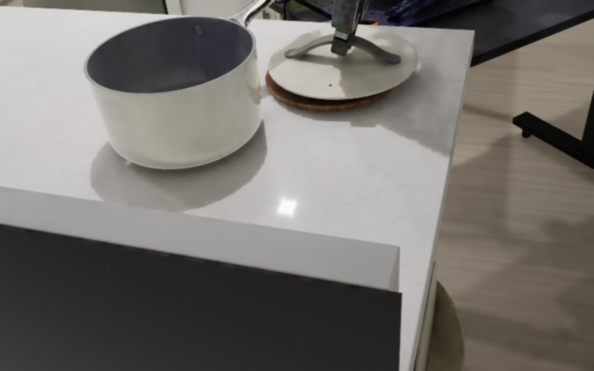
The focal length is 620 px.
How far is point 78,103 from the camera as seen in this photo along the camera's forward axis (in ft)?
2.829

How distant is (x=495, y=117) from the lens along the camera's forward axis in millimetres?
2437

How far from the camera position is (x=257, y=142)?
0.750 meters

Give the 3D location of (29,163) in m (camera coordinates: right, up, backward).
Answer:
(-0.325, 0.027, -0.754)

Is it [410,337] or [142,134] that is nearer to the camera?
[410,337]

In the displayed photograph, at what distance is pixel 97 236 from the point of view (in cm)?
40.6

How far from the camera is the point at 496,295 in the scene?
1735 millimetres

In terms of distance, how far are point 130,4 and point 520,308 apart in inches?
66.60

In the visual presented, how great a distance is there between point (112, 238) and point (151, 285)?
1.59 inches

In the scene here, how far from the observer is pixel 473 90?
2.606m

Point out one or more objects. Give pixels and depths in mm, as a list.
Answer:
- cream lid [298,68]: 830 mm
- cream pot [175,72]: 832 mm

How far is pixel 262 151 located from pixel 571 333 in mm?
1238

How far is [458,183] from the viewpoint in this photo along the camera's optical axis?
213.4cm

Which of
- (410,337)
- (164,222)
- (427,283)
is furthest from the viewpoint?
(427,283)

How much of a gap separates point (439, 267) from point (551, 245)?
1.154ft

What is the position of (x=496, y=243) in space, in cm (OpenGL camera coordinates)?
(61.2, -17.6, -189.5)

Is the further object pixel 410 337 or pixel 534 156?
pixel 534 156

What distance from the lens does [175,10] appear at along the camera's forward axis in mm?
2247
